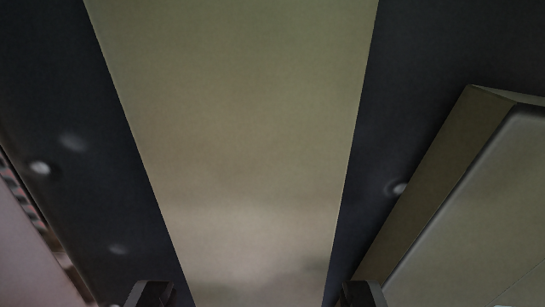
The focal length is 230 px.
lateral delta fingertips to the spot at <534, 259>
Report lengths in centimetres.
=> 13.2cm to the right, roughly.
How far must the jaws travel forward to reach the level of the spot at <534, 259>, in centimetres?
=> It's 0.7cm.
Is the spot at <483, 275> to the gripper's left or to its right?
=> Right for the spot at <483, 275>.
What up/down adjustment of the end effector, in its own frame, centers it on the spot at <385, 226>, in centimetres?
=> Move the gripper 1.2cm up.
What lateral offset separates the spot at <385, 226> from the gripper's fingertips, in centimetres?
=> 6.7cm to the right, approximately.
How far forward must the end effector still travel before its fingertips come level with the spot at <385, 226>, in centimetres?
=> 2.5cm or so.
